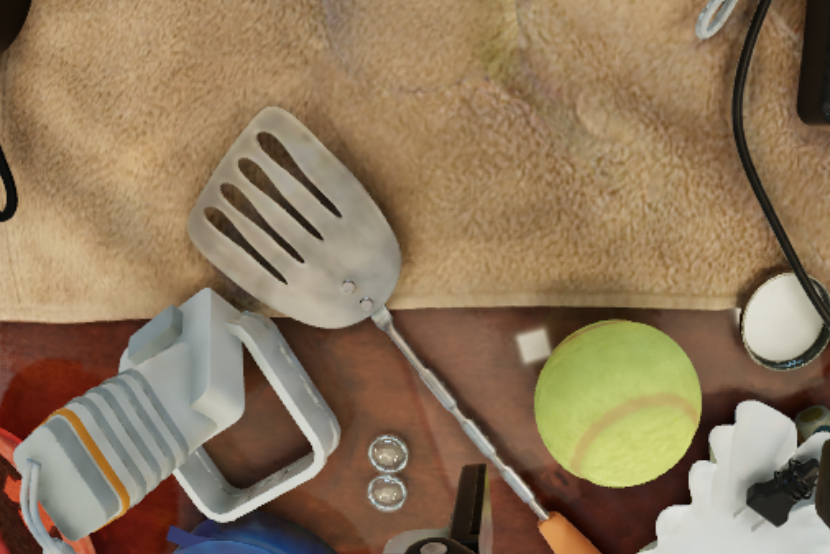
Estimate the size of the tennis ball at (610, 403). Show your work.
Physical size ≈ 6.1 cm
Opposite edges: (534, 403), (701, 403)
Size in the image = 701 − 534 = 167 px
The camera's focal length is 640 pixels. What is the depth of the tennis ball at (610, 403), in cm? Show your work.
Depth = focal length × physical size ÷ size in the image = 640 × 6.1 ÷ 167 = 23.4 cm
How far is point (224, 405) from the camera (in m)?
0.219
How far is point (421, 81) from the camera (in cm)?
24.1
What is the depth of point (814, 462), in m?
0.255
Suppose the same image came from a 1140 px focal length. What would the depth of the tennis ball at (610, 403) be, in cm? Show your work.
Depth = focal length × physical size ÷ size in the image = 1140 × 6.1 ÷ 167 = 41.6 cm
